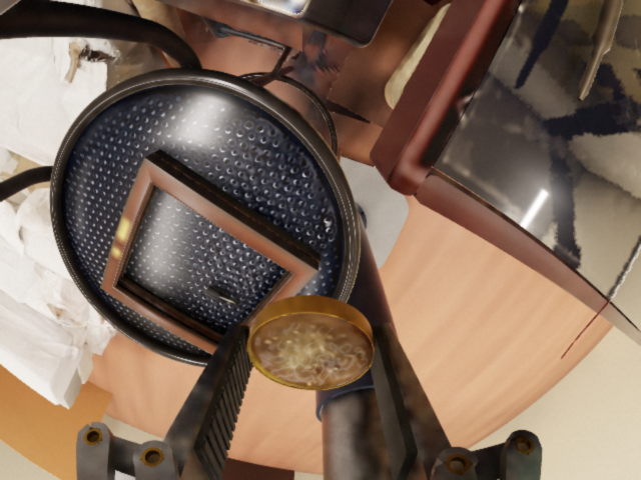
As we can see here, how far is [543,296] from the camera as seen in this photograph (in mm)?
1414

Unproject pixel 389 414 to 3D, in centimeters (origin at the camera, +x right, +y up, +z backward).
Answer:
(2.2, -5.5, -8.1)

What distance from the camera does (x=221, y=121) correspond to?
224mm

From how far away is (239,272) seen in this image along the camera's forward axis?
0.994ft

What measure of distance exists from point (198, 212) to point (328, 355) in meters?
0.17

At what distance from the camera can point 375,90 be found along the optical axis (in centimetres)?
38.9

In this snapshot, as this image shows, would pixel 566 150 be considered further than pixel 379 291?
No

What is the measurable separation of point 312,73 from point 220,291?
845mm

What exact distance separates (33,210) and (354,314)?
0.82 meters

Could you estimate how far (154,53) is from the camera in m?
0.59

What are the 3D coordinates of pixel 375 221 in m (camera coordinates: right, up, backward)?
(0.207, 0.070, -1.115)

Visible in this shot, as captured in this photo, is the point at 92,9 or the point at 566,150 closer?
the point at 566,150

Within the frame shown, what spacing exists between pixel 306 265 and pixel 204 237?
0.11m

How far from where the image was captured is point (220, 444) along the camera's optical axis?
0.07 metres

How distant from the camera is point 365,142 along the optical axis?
100.5 cm

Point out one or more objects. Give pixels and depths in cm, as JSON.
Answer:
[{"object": "round golden-brown container", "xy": [323, 360], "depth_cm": 12.0}]

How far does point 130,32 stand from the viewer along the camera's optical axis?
13.5 cm

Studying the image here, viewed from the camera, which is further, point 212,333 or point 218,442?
point 212,333
